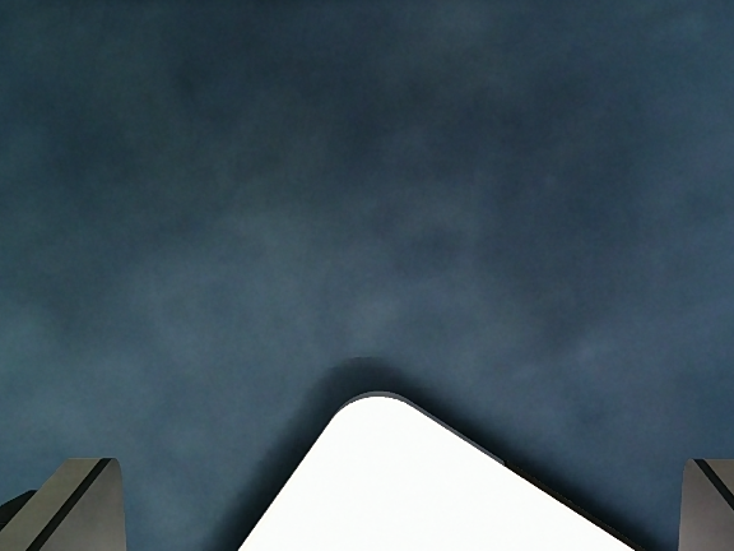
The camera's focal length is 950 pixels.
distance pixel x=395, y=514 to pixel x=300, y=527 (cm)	1.9
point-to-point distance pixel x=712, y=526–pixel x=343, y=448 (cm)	7.4
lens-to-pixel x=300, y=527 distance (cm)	18.6
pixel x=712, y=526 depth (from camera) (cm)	12.8
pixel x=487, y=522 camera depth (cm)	18.4
